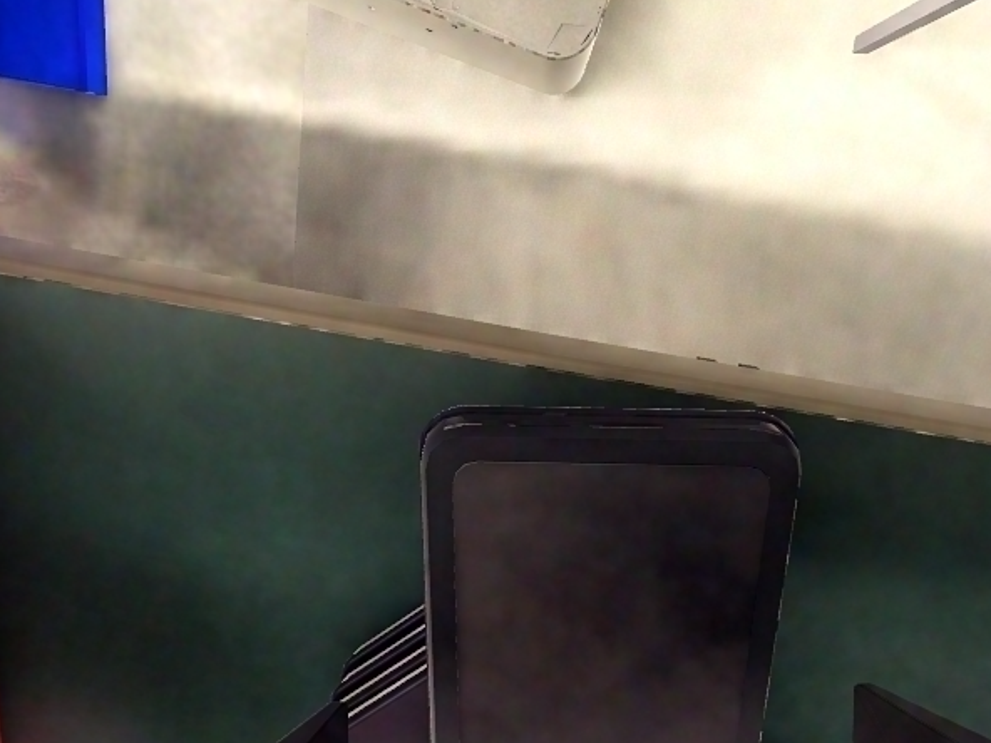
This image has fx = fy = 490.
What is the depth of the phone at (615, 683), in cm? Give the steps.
Physical span ≈ 7.2 cm
Opposite edges: (426, 683), (770, 683)
Span in the image = 770 − 426 = 344 px
Distance from the camera = focal length × physical span / span in the image = 490 × 7.2 / 344 = 10.3 cm
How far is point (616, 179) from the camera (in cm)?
85.3
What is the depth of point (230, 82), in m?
0.825
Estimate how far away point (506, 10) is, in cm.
57.5
